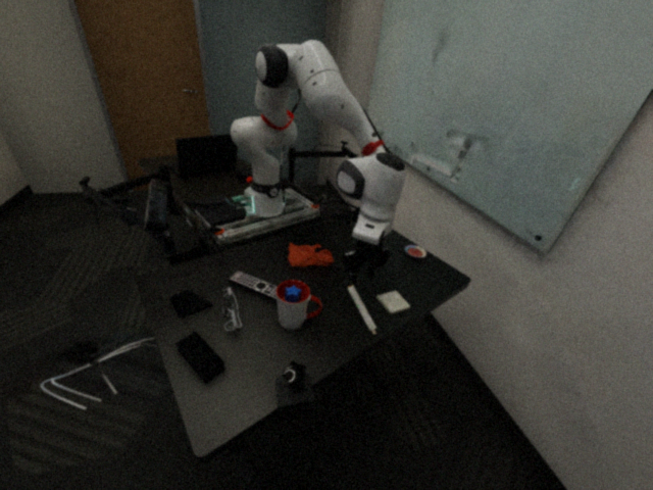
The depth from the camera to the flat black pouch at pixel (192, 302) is 0.82 m.
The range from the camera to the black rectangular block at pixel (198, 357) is 0.67 m.
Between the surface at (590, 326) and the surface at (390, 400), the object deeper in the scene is the surface at (390, 400).
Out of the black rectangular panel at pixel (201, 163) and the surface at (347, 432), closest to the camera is the surface at (347, 432).
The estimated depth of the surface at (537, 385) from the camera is 1.25 m.
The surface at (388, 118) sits 2.15 m from the camera.
